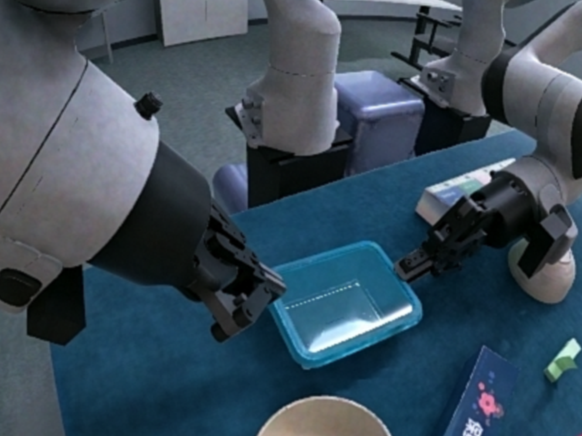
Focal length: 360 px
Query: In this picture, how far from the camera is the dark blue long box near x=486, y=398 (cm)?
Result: It's about 27.9 cm away.
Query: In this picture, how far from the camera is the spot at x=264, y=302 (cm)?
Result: It's about 22.3 cm away.
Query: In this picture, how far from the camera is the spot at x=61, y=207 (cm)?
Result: It's about 11.4 cm away.
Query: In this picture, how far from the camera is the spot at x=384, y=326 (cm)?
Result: It's about 31.7 cm away.
